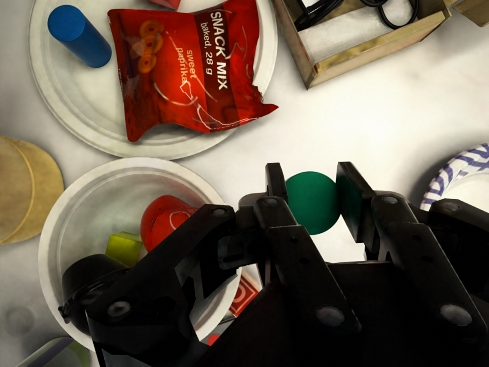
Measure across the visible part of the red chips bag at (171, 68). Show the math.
Real span ≈ 12.4 cm
Endpoints: (118, 78), (254, 55)
Span in the image = √((254 - 118)² + (78 - 55)²) = 138 px
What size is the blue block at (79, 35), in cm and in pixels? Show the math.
Real span ≈ 6.1 cm
Endpoints: (53, 9), (106, 63)
Span in the image = √((106 - 53)² + (63 - 9)²) = 76 px
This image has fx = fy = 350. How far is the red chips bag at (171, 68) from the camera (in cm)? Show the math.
Distance = focal length × real span / span in the image = 350 × 12.4 / 138 = 31.4 cm
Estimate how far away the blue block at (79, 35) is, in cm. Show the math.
Distance = focal length × real span / span in the image = 350 × 6.1 / 76 = 28.1 cm
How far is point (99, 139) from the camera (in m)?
0.31
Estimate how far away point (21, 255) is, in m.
0.33
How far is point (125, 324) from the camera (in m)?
0.08
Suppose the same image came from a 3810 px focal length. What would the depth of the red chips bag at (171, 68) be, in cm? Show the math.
Distance = focal length × real span / span in the image = 3810 × 12.4 / 138 = 342.3 cm
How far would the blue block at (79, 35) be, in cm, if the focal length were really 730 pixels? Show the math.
Distance = focal length × real span / span in the image = 730 × 6.1 / 76 = 58.6 cm
